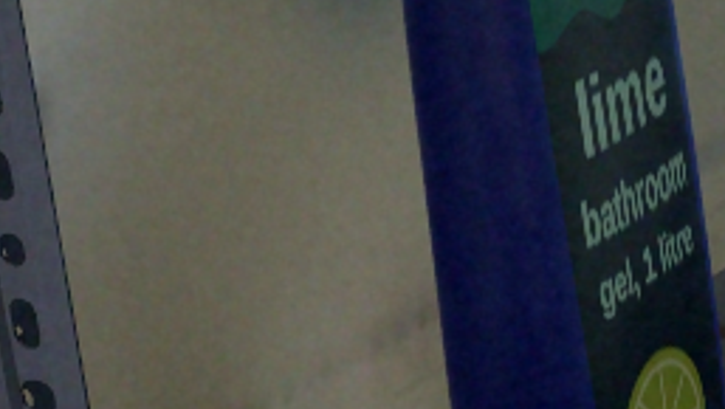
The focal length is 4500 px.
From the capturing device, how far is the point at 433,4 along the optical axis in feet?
3.661

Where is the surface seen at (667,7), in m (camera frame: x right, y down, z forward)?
(0.079, -0.051, 1.171)

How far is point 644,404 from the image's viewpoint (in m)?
1.158

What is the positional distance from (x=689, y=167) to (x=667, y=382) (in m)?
0.058

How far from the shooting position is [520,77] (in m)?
1.117

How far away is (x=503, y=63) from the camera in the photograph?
1114mm

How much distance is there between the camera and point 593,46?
1134 mm

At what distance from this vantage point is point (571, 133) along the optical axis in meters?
1.128

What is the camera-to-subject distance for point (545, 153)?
112.3 centimetres

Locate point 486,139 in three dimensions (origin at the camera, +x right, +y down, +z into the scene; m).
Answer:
(0.031, -0.016, 1.120)

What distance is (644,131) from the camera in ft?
3.795

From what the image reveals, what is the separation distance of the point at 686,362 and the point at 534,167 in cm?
8.6

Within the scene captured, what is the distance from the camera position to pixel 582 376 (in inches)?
44.81

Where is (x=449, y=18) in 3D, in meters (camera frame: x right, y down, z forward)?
(0.022, -0.046, 1.114)

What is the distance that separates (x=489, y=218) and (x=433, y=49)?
0.147 ft

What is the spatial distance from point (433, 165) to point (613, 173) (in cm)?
4.8

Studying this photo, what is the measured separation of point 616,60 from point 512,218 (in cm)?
5.2
